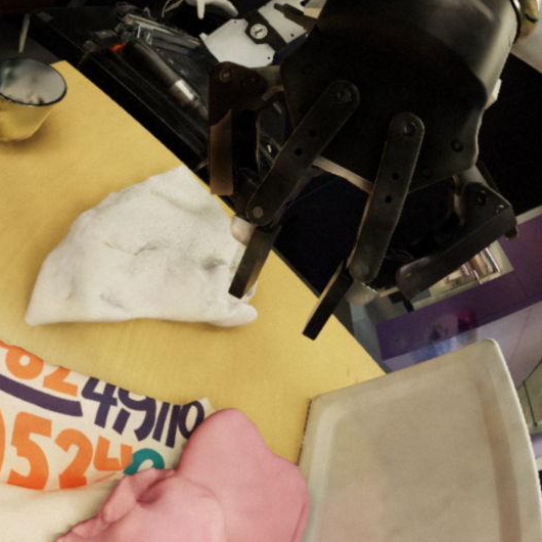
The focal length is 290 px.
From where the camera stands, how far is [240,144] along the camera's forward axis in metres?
0.130

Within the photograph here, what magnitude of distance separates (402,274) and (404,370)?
10.99 inches

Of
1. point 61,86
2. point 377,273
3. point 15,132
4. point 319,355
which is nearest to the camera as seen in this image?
point 377,273

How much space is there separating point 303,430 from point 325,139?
36.9 centimetres

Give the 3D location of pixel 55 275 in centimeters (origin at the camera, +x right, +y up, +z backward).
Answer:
(-14.0, 0.1, -15.2)

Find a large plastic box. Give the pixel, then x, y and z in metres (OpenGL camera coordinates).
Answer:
(441,518), at (0.158, -0.214, -0.156)

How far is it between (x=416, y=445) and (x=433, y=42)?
12.97 inches

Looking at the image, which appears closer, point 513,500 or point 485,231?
point 485,231

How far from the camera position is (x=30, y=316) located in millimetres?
145

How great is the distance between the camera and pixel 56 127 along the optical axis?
0.218m

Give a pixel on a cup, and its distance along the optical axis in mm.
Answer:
(25, 94), 174 mm

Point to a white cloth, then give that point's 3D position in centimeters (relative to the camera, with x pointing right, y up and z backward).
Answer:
(149,258), at (-10.0, 1.2, -22.6)

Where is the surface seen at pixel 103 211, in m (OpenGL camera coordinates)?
(-0.123, 0.048, -0.188)

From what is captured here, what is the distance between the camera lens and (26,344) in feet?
0.453

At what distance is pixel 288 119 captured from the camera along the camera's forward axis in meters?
1.546

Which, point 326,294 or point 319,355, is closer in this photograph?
point 326,294

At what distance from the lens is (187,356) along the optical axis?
0.835 ft

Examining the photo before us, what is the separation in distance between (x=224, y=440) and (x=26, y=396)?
149 millimetres

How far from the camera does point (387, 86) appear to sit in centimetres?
8.7

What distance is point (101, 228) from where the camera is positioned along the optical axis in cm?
17.9
